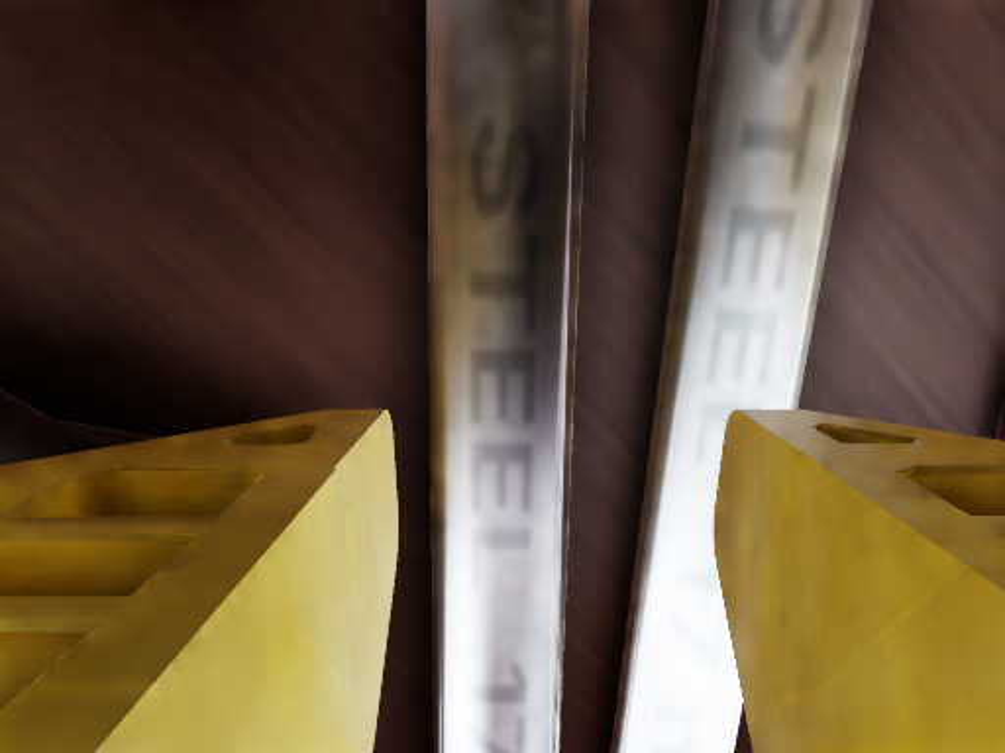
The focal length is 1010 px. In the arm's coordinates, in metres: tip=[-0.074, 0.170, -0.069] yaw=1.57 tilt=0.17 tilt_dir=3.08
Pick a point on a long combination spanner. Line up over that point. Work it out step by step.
Long combination spanner: pixel (495, 648)
Spot straight below the gripper: (550, 424)
Gap right in the picture ≈ -0.005 m
Gap up in the picture ≈ -0.024 m
Picture right, in the arm's axes = (cos(yaw), sin(yaw)) = (cos(1.57), sin(1.57)) = (0.001, 1.000)
Picture up, in the arm's axes = (-sin(yaw), cos(yaw)) = (-1.000, 0.001)
Move = gap right × picture right + gap up × picture up = -0.005 × (0.001, 1.000) + (-0.024) × (-1.000, 0.001) = (0.024, -0.005) m
Goal = tip + move = (-0.074, 0.170) + (0.024, -0.005) = (-0.050, 0.165) m
Length of the move = √(0.024² + (-0.005)²) = 0.025 m
Lined up before the move (within 0.02 m)? 0.025 ≥ 0.02, so no
